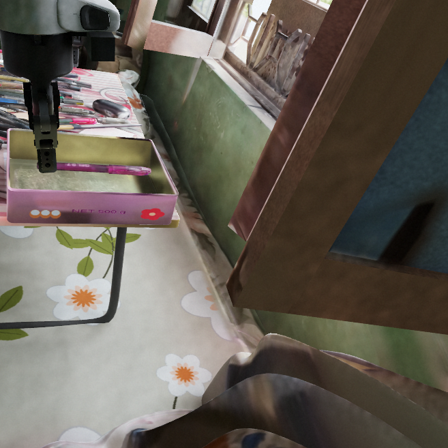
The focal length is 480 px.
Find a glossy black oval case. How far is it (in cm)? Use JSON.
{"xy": [103, 109], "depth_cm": 90.1}
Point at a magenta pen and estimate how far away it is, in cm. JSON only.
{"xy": [92, 167], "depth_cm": 62.1}
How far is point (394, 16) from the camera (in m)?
0.325
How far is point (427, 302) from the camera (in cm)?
50.7
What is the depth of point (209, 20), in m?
1.430
